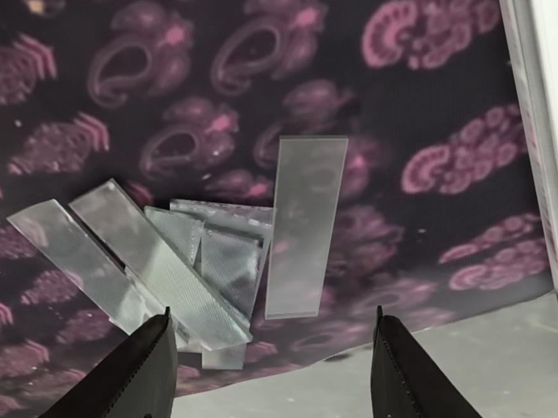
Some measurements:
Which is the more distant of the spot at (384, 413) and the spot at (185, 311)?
spot at (185, 311)
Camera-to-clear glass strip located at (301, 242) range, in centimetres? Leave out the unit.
21.6
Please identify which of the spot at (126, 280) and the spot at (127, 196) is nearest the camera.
spot at (127, 196)
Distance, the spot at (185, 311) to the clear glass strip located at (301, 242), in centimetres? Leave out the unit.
6.7
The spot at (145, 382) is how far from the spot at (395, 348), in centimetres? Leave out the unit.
4.4
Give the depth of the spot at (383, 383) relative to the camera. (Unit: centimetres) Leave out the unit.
8.9
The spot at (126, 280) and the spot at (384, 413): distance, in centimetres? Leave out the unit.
17.2
